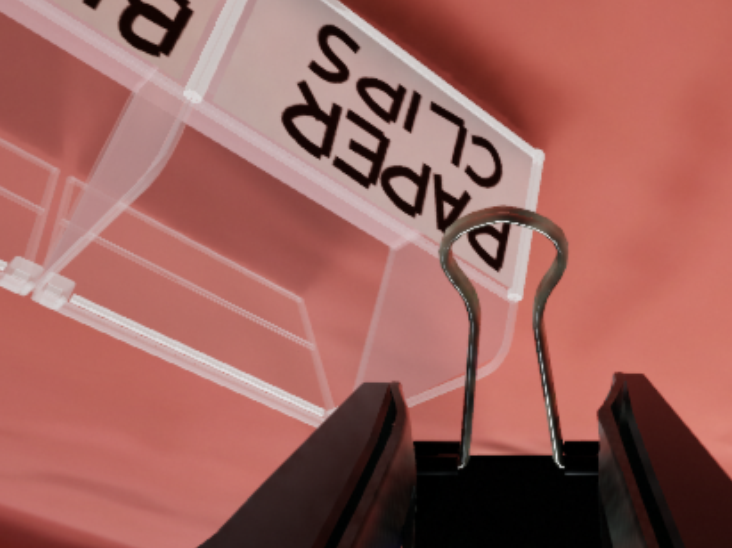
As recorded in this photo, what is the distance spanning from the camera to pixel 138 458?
0.475 meters

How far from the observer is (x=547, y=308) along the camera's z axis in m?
0.282

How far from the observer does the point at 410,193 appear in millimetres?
192

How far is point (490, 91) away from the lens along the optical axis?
211mm

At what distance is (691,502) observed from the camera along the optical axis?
66 millimetres

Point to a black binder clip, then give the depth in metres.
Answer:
(535, 502), 0.099 metres

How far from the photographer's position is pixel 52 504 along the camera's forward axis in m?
0.571

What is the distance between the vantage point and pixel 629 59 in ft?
0.631

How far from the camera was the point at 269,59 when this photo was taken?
0.182 metres
